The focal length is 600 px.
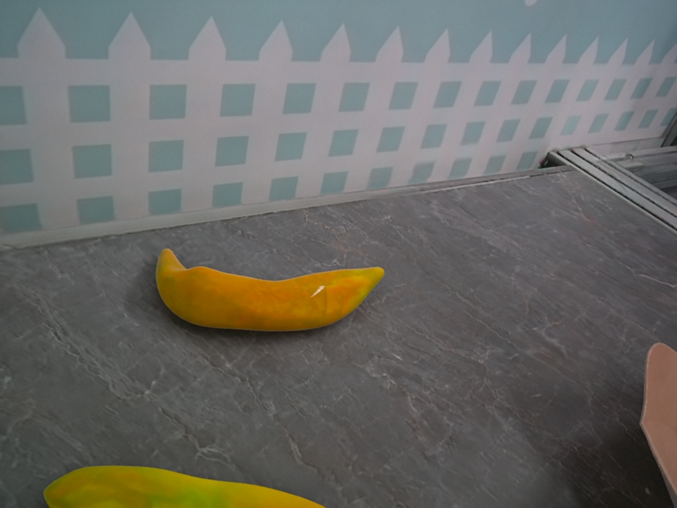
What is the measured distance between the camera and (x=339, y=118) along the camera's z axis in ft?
1.922

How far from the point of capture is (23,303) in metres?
0.398

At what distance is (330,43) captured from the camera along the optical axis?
52.8 centimetres

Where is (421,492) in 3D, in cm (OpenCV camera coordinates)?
(4.7, 13.6, 33.9)

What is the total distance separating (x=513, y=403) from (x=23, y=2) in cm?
42.5

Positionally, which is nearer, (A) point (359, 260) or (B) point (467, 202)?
(A) point (359, 260)

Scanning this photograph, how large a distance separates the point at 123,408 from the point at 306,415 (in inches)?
4.23

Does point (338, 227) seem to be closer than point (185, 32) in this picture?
No

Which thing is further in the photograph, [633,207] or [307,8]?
[633,207]

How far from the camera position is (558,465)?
1.223 feet

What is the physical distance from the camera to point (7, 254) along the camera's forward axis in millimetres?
434

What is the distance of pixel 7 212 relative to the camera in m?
0.474

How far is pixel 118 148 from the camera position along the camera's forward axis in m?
0.489

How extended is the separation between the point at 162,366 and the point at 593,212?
517 millimetres

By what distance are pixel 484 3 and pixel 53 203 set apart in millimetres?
441

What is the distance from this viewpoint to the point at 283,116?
0.551 m

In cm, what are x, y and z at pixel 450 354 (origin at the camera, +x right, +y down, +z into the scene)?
(8.2, 7.4, 43.7)
